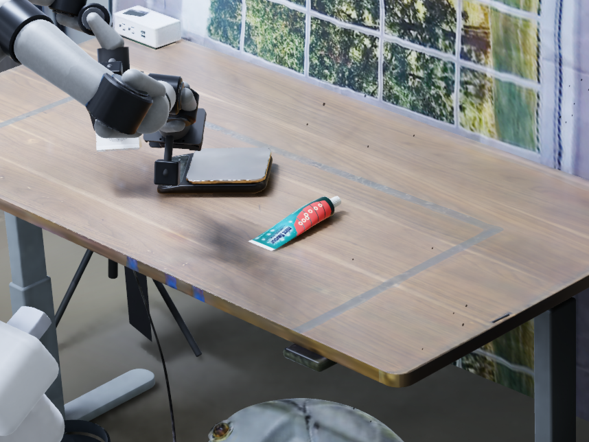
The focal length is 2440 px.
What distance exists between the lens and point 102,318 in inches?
230.58

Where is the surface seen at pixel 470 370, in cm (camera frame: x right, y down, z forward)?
(34.5, 29.4, 478.5)

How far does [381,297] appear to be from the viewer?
13.157 ft

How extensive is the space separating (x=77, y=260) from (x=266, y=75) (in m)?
1.39

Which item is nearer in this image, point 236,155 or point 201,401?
point 236,155

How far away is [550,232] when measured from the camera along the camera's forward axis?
4196 mm

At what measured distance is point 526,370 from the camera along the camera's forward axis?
15.318 feet

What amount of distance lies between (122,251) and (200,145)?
8.97 inches

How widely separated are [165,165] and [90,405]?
138.2 centimetres

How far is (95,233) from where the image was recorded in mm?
4282

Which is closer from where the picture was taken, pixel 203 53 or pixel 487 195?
pixel 487 195

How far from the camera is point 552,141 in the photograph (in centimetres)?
442.0

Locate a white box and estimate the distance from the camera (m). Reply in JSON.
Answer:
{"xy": [158, 33], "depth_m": 5.045}

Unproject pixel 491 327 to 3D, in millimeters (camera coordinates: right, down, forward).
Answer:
(315, 170, 3899)

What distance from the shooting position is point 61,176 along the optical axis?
14.795 ft

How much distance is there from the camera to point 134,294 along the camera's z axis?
18.403 feet

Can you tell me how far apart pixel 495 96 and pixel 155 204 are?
65.8cm

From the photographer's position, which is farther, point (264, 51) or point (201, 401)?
point (201, 401)
